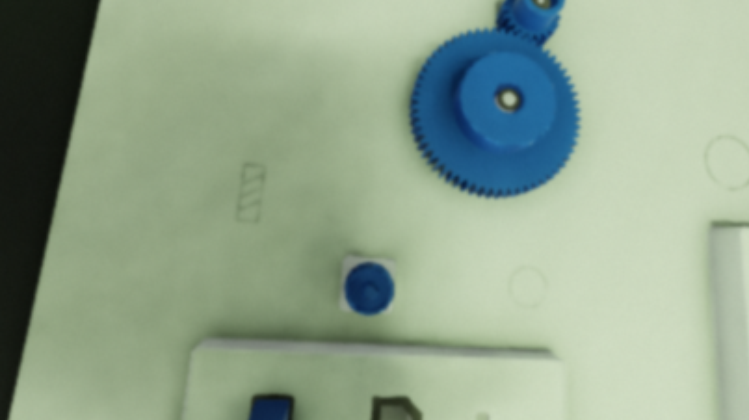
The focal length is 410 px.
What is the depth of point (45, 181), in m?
0.14
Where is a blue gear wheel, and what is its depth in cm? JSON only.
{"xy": [532, 136], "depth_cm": 13.3}
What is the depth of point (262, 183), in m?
0.14
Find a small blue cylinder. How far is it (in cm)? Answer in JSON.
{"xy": [368, 288], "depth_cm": 10.5}
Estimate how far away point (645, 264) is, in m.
0.15
